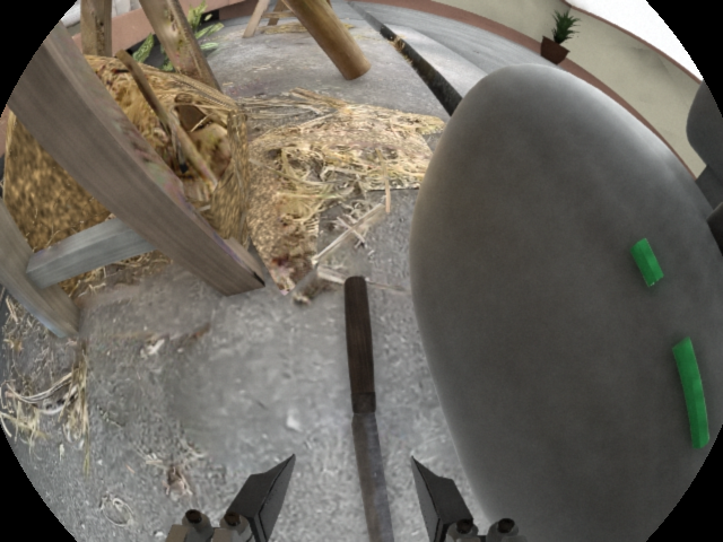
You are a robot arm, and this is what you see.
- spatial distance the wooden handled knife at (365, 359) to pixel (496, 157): 20 cm.
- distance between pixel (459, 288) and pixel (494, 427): 8 cm.
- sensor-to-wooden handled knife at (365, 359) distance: 25 cm.
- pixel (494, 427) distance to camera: 12 cm.
